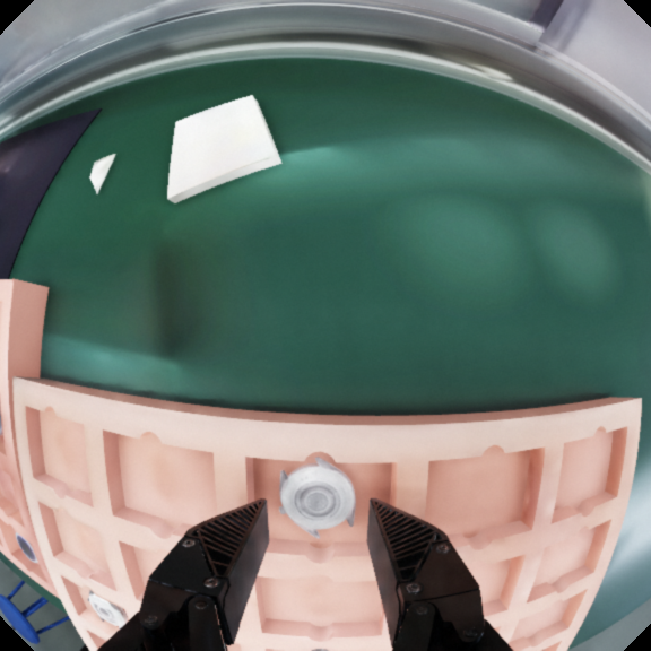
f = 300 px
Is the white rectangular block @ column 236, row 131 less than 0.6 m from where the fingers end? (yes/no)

yes

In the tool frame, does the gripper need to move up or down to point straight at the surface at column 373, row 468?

up

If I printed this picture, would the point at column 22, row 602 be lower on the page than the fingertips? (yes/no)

yes

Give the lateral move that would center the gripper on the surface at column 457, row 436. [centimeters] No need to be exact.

right 7 cm

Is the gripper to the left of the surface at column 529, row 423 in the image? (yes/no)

yes

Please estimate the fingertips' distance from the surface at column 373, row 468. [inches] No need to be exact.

2 in

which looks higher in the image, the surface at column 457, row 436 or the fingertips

the surface at column 457, row 436

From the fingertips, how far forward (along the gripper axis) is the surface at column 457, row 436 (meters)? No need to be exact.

0.01 m

